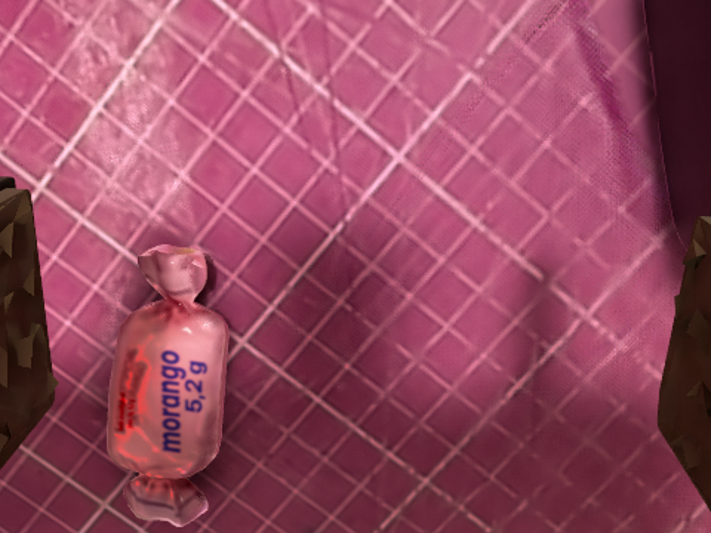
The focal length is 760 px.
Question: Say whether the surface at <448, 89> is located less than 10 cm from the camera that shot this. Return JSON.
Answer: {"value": false}

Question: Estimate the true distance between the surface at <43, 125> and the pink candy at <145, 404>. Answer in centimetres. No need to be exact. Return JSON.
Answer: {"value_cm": 6}

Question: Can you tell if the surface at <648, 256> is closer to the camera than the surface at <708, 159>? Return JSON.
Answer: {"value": false}

